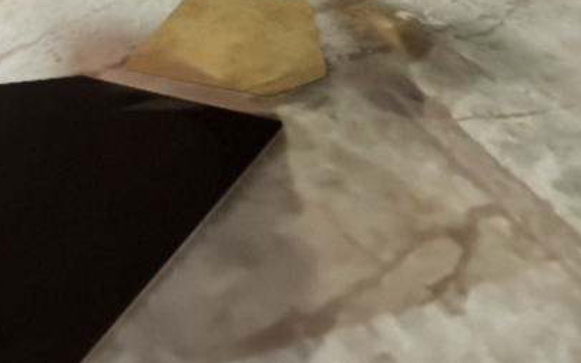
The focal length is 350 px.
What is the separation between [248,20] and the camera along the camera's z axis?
45.6 cm

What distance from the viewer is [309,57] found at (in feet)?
1.396

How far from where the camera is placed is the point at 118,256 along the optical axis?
0.279 metres

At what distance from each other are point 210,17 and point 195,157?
0.803 feet

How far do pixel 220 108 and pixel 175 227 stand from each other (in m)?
0.138

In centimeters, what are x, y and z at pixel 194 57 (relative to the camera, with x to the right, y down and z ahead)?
(-13.0, -16.2, 41.0)

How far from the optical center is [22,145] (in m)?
0.317

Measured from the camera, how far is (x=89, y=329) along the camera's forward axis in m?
0.253

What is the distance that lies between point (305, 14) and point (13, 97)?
1.278 ft

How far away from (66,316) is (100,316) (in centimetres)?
2.5

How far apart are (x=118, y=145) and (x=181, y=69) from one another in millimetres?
130

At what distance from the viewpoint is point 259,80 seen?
0.399 metres

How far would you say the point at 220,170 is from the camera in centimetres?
32.8

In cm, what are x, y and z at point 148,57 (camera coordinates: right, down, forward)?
(-18.9, -16.2, 40.3)

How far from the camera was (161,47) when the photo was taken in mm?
415

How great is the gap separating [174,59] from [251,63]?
0.325 ft

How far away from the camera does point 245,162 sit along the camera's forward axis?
1.097 ft

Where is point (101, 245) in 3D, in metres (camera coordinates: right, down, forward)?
(-0.162, 0.050, 0.281)
